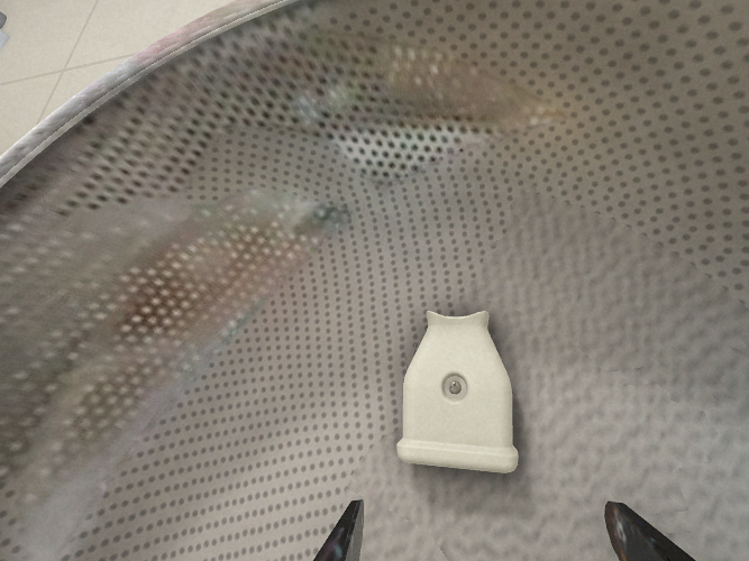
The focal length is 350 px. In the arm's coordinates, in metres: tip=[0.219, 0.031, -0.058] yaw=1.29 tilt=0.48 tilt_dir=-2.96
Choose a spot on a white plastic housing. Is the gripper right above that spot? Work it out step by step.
White plastic housing: at (455, 368)
Where the gripper would land: (491, 465)
Error right in the image ~ -0.010 m
Error up in the image ~ 0.026 m
Image right, in the arm's axes = (cos(yaw), sin(yaw)) = (cos(1.29), sin(1.29)) = (0.277, 0.961)
Image up, in the arm's axes = (-sin(yaw), cos(yaw)) = (-0.961, 0.277)
Move = error right * image right + error up * image up = -0.010 * (0.277, 0.961) + 0.026 * (-0.961, 0.277) = (-0.028, -0.002) m
Goal = tip + move = (0.219, 0.031) + (-0.028, -0.002) = (0.191, 0.029) m
Length of the move = sqrt((-0.028)**2 + (-0.002)**2) = 0.028 m
Lined up (within 0.02 m)? 0.028 >= 0.02, so no
